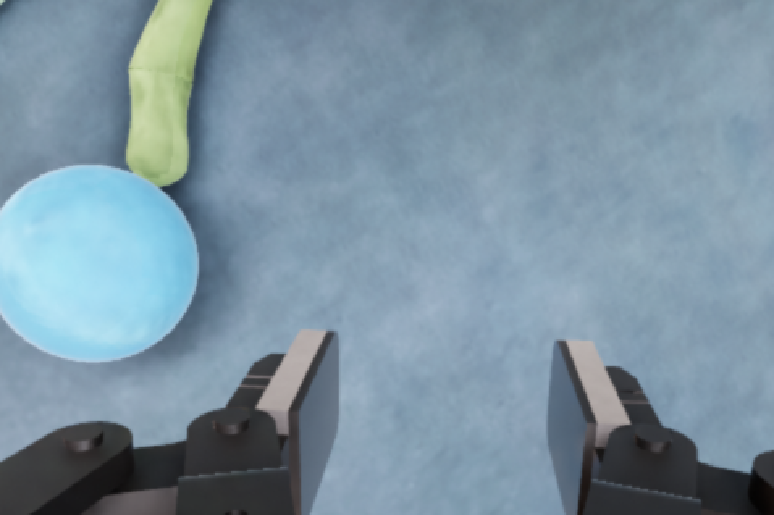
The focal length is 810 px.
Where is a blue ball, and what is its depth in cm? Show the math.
Pixel: (105, 242)
Edge pixels: (18, 190), (164, 336)
Span in pixels = sqrt((164 - 18)^2 + (336 - 190)^2) = 206 px
Real span: about 6.0 cm
Depth = focal length * real span / span in pixels = 810 * 6.0 / 206 = 23.6 cm
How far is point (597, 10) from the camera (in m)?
0.282
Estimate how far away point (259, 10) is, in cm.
28.4
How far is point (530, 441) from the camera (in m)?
0.294
